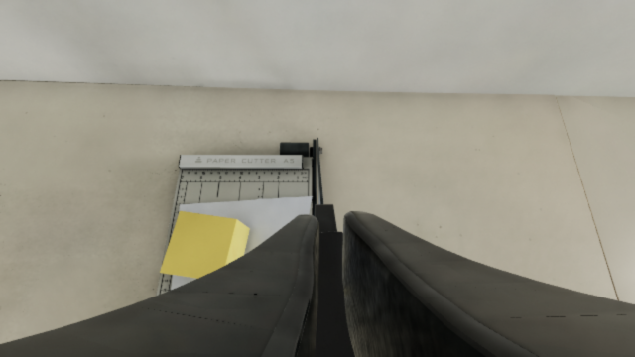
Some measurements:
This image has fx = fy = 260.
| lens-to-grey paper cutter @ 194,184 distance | 34 centimeters |
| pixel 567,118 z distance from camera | 42 centimeters |
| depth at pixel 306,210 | 33 centimeters |
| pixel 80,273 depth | 34 centimeters |
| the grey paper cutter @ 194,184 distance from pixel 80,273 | 18 centimeters |
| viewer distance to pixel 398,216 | 37 centimeters |
